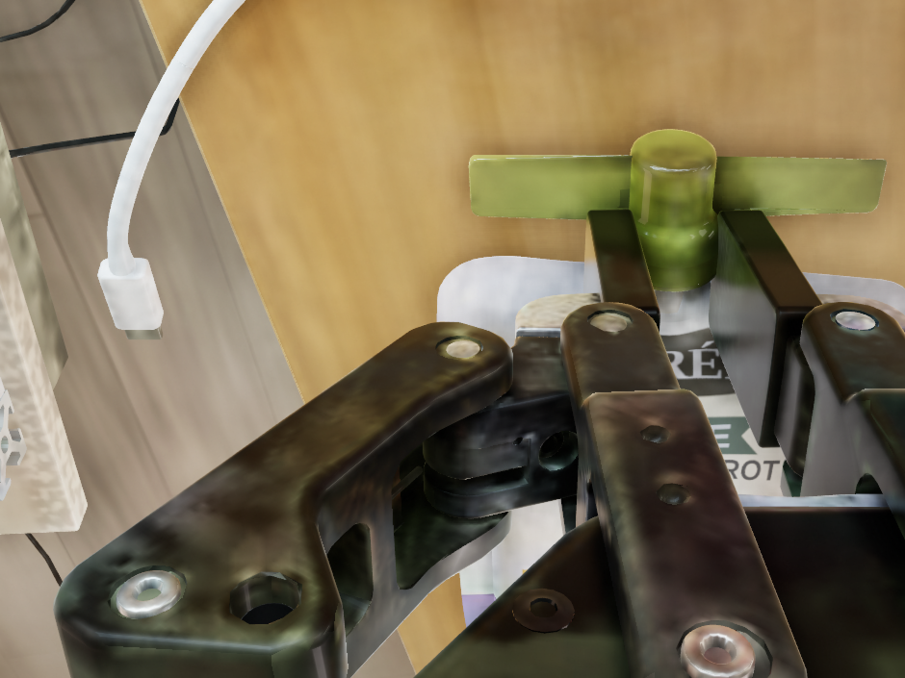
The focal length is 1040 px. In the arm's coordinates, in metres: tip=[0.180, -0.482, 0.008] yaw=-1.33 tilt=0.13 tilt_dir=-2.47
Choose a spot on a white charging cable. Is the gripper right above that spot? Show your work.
White charging cable: at (121, 297)
Going straight down, the gripper lands at: (663, 249)
Gap right in the picture ≈ -0.096 m
Gap up in the picture ≈ -0.015 m
Picture right, in the arm's axes = (cos(yaw), sin(yaw)) = (cos(-1.33), sin(-1.33)) = (0.238, -0.971)
Picture up, in the arm's axes = (-sin(yaw), cos(yaw)) = (0.971, 0.238)
Move = gap right × picture right + gap up × picture up = -0.096 × (0.238, -0.971) + (-0.015) × (0.971, 0.238) = (-0.037, 0.090) m
New position = tip + move = (0.180, -0.482) + (-0.037, 0.090) = (0.143, -0.392) m
Length of the move = √((-0.037)² + 0.090²) = 0.097 m
Lined up (within 0.02 m)? 0.097 ≥ 0.02, so no
